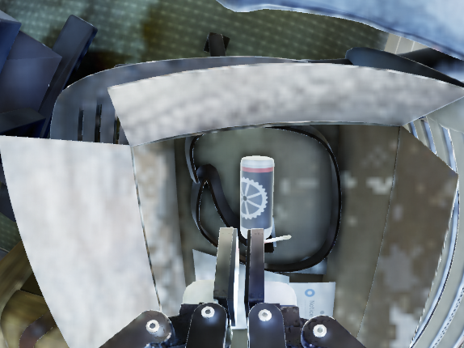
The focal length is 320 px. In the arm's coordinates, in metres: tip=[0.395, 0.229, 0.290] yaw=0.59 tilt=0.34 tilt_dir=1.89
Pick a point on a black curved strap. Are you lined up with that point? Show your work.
Black curved strap: at (207, 176)
Spot straight below the gripper: (230, 139)
Error right in the picture ≈ -0.029 m
Error up in the picture ≈ -0.036 m
Picture right, in the arm's axes = (cos(yaw), sin(yaw)) = (cos(0.59), sin(0.59)) = (0.831, 0.556)
Picture up, in the arm's axes = (-sin(yaw), cos(yaw)) = (-0.556, 0.831)
Move = error right * picture right + error up * picture up = -0.029 * (0.831, 0.556) + (-0.036) * (-0.556, 0.831) = (-0.004, -0.046) m
Target = tip + move = (0.395, 0.229) + (-0.004, -0.046) = (0.391, 0.183) m
Distance to move = sqrt((-0.004)^2 + (-0.046)^2) = 0.046 m
Lined up (within 0.02 m)? 0.046 >= 0.02, so no
